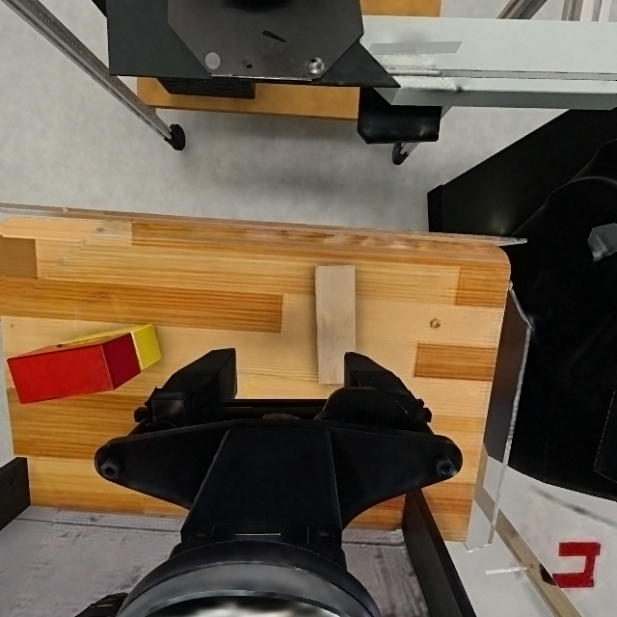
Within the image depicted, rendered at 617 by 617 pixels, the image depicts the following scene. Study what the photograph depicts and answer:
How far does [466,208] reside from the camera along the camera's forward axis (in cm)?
56.4

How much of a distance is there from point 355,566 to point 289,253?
24.4 centimetres

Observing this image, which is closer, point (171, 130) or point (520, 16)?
point (520, 16)

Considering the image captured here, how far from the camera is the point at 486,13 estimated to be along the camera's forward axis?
67.5 centimetres

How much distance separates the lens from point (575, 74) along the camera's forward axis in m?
0.189

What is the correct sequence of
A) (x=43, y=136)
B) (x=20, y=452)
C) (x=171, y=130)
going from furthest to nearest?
(x=43, y=136)
(x=171, y=130)
(x=20, y=452)

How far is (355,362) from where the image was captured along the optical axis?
0.132 meters

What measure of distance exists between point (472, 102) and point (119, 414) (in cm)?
35.7

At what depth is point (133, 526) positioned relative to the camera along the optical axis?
0.248 meters

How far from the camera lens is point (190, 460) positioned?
83mm

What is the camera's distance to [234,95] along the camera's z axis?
53.5 cm

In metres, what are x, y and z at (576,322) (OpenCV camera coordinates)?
(0.277, 0.014, 0.308)

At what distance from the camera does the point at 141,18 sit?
185 millimetres

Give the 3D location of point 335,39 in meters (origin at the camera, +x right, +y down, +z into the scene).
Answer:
(0.017, -0.166, 0.183)

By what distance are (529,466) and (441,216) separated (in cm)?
49.7

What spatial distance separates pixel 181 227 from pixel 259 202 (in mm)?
554

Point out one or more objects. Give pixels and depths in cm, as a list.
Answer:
- red arch (76, 366): 17.9 cm
- wooden rectangular block (333, 298): 21.7 cm
- yellow block (148, 345): 22.4 cm

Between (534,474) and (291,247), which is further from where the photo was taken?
(534,474)
